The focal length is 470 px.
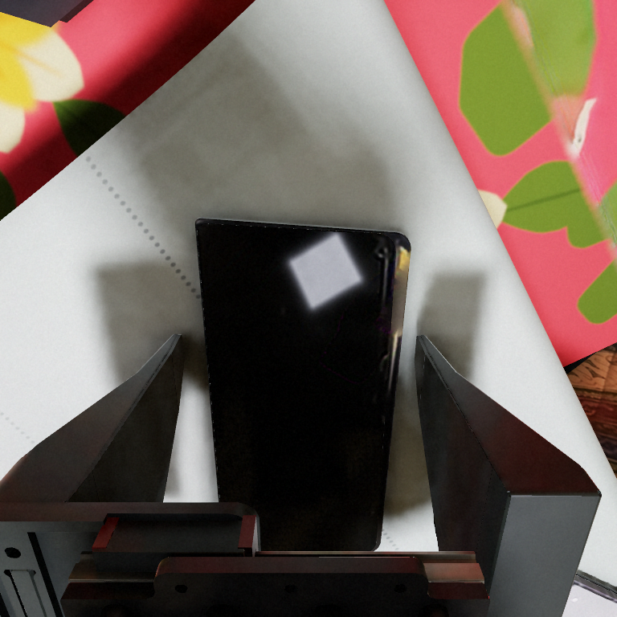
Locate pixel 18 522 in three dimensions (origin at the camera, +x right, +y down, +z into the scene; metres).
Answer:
(-0.058, 0.043, 0.094)

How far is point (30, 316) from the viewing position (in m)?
0.17

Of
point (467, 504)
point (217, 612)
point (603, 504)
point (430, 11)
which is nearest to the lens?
point (217, 612)

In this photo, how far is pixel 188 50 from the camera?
288 mm

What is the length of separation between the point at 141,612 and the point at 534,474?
0.09 metres

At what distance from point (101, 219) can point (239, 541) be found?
11.4cm

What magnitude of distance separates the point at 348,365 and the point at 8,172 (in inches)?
11.34

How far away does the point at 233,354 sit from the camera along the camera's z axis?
171 mm

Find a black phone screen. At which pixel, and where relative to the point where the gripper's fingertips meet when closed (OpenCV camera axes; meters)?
[327,377], offset (0.010, 0.004, -0.003)

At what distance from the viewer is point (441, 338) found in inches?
6.80

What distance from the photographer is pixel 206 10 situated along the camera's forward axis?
0.911 feet

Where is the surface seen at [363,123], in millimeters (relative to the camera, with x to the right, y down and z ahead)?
(17, -57, 143)

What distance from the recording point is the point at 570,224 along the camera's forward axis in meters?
0.36

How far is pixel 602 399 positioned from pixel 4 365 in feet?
1.45

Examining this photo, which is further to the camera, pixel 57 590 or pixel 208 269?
pixel 208 269

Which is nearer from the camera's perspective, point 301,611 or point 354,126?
point 301,611

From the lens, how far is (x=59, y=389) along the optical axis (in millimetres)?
183

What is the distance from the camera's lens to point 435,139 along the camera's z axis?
14.6 centimetres
